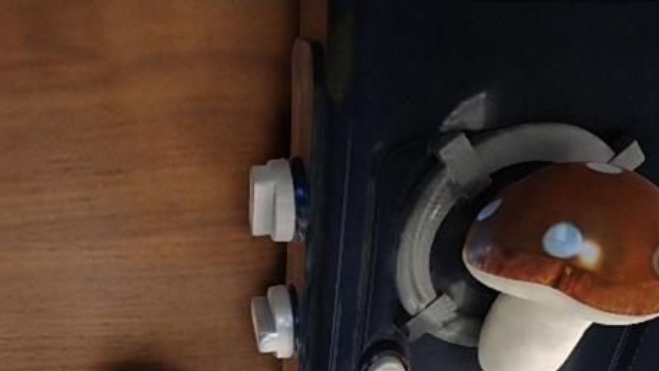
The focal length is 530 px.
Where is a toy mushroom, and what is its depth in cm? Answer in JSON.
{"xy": [618, 250], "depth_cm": 11.8}
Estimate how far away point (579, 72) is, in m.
0.146
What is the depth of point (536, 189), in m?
0.132
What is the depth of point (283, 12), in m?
0.169
